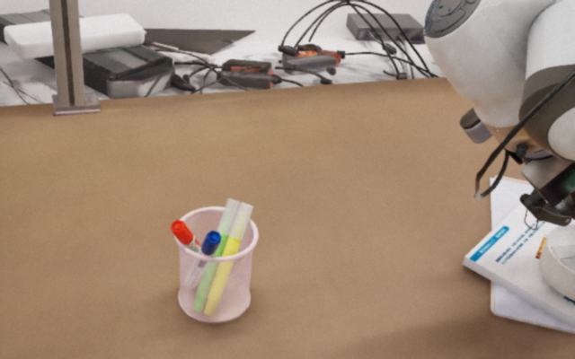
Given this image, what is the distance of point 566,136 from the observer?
0.561 m

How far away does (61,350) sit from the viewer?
0.757 m

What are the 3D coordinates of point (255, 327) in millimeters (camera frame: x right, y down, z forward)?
(-35, 162, 809)

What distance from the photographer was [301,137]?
1.148 m

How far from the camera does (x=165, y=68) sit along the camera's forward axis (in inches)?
49.12

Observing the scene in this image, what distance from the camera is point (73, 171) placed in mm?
1017

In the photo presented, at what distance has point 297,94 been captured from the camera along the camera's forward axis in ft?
4.147

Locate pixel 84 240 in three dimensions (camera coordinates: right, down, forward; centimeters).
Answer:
(-24.9, 7.5, 90.0)

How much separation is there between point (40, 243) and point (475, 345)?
523 millimetres

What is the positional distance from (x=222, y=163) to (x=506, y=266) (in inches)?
16.47

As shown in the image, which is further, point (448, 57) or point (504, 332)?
point (504, 332)

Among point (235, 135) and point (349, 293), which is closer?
point (349, 293)

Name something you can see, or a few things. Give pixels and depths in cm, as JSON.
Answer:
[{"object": "pink pen cup", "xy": [211, 284], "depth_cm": 77.6}, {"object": "white rectangular box", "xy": [115, 32], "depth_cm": 125.6}, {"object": "white clipboard", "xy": [499, 298], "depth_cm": 87.8}, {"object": "yellow highlighter", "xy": [239, 232], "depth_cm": 79.8}, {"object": "blue capped marker", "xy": [208, 249], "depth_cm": 73.5}]

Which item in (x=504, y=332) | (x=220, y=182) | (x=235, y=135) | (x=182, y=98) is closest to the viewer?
(x=504, y=332)

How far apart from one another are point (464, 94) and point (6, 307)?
530 millimetres

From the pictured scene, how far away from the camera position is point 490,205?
1.036 m

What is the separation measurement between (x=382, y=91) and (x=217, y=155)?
1.204 ft

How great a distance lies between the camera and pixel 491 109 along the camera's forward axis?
2.252 ft
